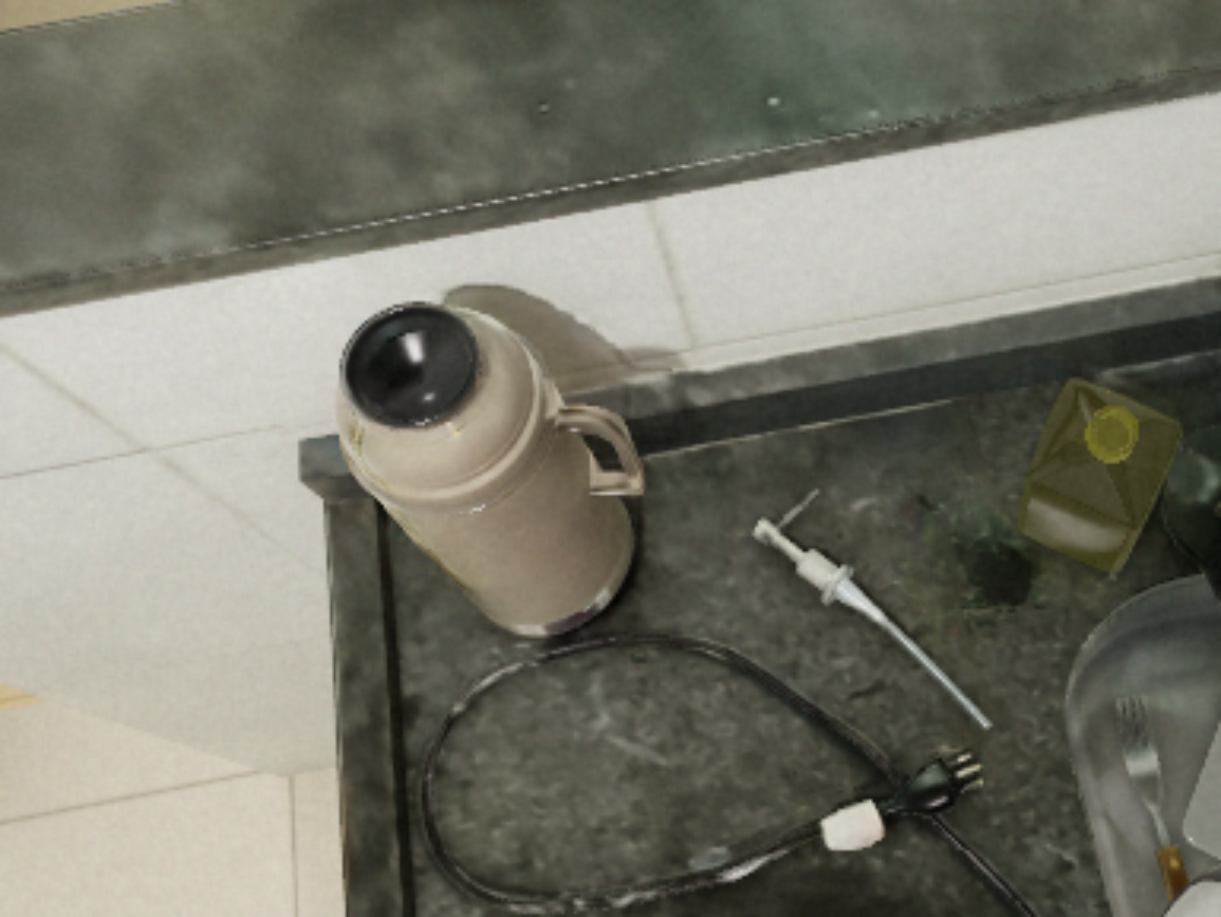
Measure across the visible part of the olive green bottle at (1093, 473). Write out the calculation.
Actual span ≈ 7.1 cm
Endpoints: (1037, 449), (1157, 501)
Span in the image = sqrt((1157 - 1037)^2 + (501 - 449)^2) = 131 px
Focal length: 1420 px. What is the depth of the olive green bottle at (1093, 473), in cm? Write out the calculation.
Distance = focal length * actual span / span in the image = 1420 * 7.1 / 131 = 77.0 cm
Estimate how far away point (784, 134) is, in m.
0.64
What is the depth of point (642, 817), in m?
0.81
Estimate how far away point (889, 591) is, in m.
0.86
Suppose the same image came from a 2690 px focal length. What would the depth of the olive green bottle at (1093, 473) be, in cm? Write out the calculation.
Distance = focal length * actual span / span in the image = 2690 * 7.1 / 131 = 145.8 cm
